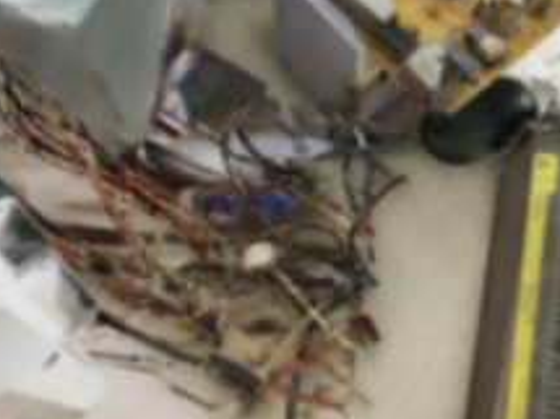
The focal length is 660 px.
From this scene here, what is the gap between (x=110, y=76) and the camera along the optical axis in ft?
1.486

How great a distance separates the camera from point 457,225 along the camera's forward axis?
49.7 cm

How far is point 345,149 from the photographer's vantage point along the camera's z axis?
0.530 m

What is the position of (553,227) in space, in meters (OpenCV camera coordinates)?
(0.185, 0.012, 0.418)

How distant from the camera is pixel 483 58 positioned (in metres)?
0.443

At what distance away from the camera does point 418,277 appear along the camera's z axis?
0.482m

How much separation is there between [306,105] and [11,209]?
0.256 meters

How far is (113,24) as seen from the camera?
0.434m

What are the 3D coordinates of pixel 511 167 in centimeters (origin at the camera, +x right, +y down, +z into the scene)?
(17.9, -3.2, 47.7)

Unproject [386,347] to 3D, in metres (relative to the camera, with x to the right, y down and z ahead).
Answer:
(0.079, 0.096, 0.463)

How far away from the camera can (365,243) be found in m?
0.489

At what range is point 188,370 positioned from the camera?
465 millimetres

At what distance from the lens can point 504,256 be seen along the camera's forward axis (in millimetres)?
440
